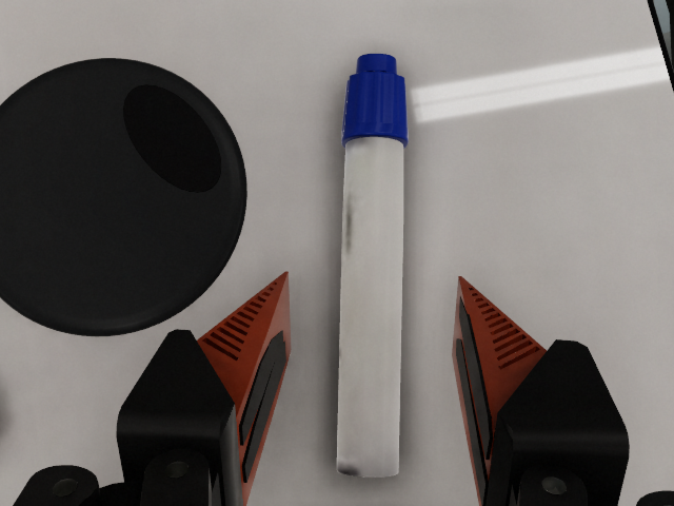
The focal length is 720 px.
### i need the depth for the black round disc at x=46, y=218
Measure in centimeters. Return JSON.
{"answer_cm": 22.7}

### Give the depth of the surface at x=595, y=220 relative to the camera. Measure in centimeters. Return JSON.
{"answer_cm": 23.2}

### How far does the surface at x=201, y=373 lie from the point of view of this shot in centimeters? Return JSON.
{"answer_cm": 14.7}

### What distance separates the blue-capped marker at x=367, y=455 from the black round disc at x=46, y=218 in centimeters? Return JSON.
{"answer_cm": 12.3}

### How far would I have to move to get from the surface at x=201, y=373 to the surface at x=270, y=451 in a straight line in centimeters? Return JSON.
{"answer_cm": 8.2}

